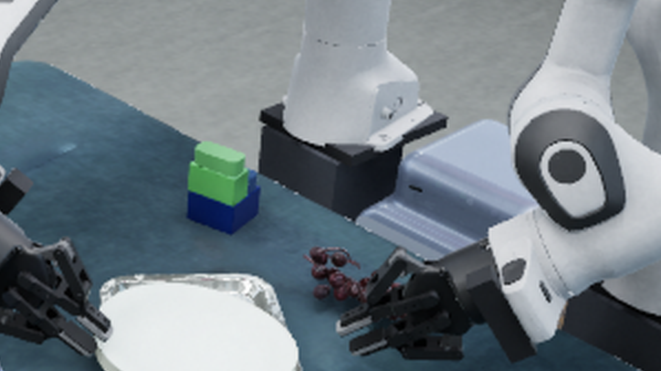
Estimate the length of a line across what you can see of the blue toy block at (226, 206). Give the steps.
Actual span ~ 9.1 cm
Edge pixels: (190, 220), (260, 194)
Span in the image = sqrt((260 - 190)**2 + (220 - 194)**2) = 75 px
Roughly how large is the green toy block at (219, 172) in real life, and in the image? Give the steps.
Actual span ~ 7.2 cm
Edge pixels: (190, 163), (247, 182)
Span in the image = sqrt((247 - 190)**2 + (182 - 163)**2) = 60 px
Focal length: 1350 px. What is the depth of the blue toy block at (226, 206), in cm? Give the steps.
Depth = focal length * actual span / span in the image = 1350 * 9.1 / 75 = 163.8 cm
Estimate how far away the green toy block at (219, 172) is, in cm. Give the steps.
Depth = focal length * actual span / span in the image = 1350 * 7.2 / 60 = 162.0 cm
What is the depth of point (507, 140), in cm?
180.3
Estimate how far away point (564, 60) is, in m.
1.287
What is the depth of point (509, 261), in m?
1.230
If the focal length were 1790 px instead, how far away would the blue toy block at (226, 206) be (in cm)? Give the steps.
Depth = focal length * actual span / span in the image = 1790 * 9.1 / 75 = 217.2 cm
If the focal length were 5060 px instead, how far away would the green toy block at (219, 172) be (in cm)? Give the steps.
Depth = focal length * actual span / span in the image = 5060 * 7.2 / 60 = 607.2 cm
